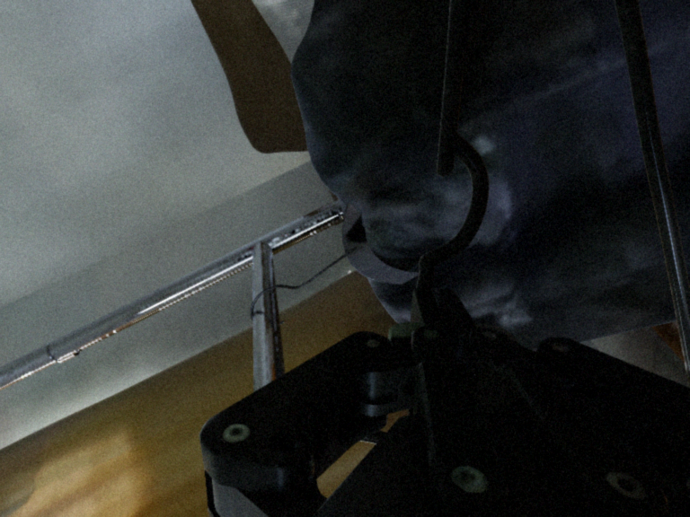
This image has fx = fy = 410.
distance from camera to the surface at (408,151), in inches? 10.6 inches
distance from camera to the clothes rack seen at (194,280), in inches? 18.0 inches
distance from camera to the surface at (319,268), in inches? 65.2 inches
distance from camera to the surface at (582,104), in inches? 12.1 inches
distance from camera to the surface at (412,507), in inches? 2.7 inches
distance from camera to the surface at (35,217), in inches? 65.0 inches
